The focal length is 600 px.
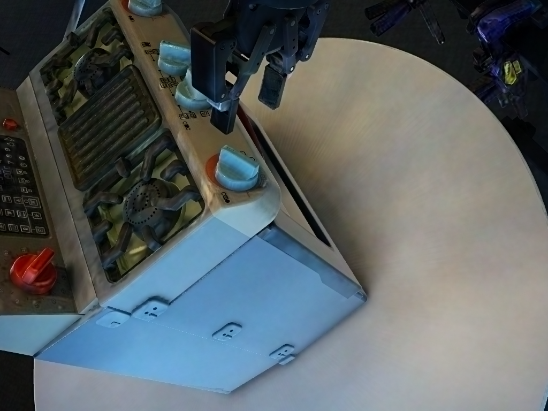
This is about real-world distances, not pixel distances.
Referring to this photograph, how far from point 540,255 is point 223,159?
0.431m

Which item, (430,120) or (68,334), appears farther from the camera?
(430,120)

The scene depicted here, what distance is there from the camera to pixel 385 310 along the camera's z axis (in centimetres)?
81.6

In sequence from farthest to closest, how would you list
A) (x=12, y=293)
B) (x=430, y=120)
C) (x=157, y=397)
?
(x=157, y=397)
(x=430, y=120)
(x=12, y=293)

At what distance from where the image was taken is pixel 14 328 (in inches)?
21.73

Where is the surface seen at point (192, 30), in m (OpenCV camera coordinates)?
(-0.058, -0.125, 0.430)

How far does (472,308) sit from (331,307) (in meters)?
0.179

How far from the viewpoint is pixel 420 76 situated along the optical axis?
91.9 cm

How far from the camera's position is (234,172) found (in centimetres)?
55.6

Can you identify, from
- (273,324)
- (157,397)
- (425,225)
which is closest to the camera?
(273,324)

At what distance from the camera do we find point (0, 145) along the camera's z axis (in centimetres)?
68.7

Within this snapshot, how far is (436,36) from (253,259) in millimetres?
699

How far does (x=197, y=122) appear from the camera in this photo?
61.1cm

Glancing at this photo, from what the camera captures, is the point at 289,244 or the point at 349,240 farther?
the point at 349,240

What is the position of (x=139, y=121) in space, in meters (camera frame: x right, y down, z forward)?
(-0.140, -0.087, 0.626)

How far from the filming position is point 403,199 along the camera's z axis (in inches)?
33.90

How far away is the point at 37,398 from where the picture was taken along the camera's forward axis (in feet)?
3.557

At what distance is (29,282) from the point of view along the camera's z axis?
55.7cm

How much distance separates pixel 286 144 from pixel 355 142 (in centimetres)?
12.6

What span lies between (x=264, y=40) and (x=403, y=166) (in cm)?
47.2

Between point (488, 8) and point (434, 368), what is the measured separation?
1.599ft

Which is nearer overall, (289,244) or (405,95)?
(289,244)

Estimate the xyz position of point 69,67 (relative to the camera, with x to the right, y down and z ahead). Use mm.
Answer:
(-249, -168, 733)
